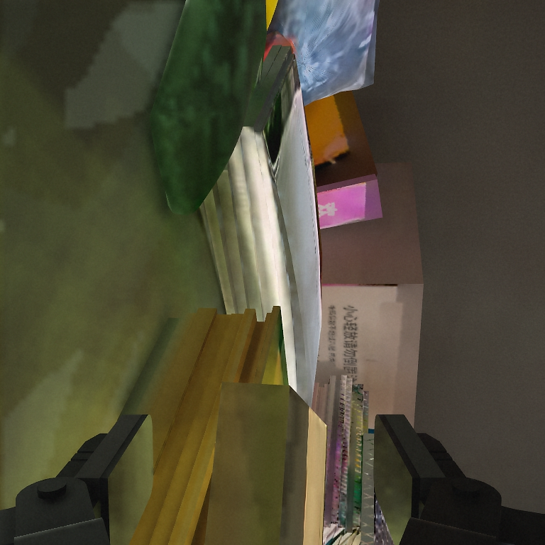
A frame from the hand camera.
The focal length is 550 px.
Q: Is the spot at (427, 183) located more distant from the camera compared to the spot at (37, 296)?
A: yes
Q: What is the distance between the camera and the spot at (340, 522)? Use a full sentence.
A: Measured from the camera, the spot at (340, 522) is 74.8 cm away.
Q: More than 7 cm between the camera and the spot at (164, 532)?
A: yes
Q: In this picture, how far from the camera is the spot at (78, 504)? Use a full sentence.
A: The distance from the camera to the spot at (78, 504) is 9.6 cm.
